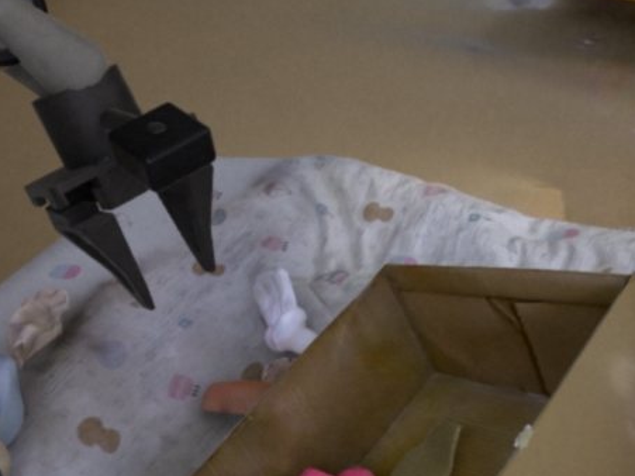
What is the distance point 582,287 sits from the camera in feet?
1.62

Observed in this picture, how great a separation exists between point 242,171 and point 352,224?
0.13 meters

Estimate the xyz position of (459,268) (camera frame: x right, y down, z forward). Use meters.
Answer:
(0.089, 0.019, 0.551)

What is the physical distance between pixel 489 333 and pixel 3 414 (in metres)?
0.31

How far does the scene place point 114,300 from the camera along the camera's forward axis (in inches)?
27.02

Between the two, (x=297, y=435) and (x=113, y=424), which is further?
(x=113, y=424)

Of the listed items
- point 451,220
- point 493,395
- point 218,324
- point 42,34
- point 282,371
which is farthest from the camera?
point 451,220

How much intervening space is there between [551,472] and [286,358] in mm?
280

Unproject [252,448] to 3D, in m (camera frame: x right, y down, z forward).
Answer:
(-0.038, 0.124, 0.519)

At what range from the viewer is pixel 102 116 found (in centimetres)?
51.3

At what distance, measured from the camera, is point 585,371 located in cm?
42.9

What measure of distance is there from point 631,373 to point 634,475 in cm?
5.1

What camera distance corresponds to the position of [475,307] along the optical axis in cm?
56.0

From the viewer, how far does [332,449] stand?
1.851ft

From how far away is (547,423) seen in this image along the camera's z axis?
0.41 m

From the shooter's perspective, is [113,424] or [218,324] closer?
[113,424]

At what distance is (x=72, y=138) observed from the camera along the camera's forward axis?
20.47 inches
